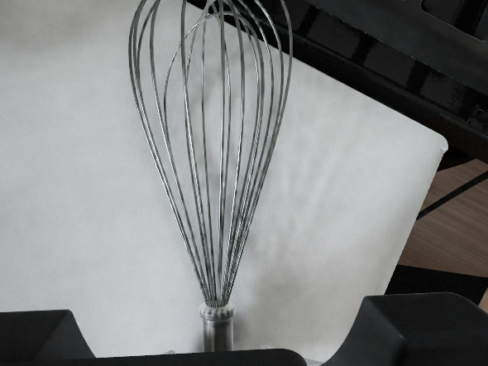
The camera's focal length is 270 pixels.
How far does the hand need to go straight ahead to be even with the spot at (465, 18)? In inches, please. Approximately 5.5 in.
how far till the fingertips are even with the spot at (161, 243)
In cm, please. 3.7 cm along the approach axis.
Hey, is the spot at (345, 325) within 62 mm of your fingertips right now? Nope
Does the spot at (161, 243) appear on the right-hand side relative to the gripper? Nope
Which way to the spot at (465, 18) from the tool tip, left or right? right
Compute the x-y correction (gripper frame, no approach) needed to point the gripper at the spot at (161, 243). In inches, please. It's 1.3 in to the left and 1.9 in up in the gripper's frame.
